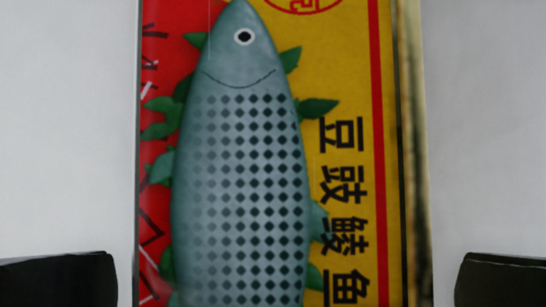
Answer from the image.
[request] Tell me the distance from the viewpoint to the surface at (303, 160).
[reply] I'd estimate 8.8 cm.
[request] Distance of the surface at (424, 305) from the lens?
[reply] 8.4 cm.
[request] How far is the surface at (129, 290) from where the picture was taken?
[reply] 15.3 cm from the camera.
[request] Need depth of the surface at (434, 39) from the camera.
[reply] That's 16.6 cm.
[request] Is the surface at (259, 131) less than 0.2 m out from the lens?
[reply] yes
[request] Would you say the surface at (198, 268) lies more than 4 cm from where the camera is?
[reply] yes
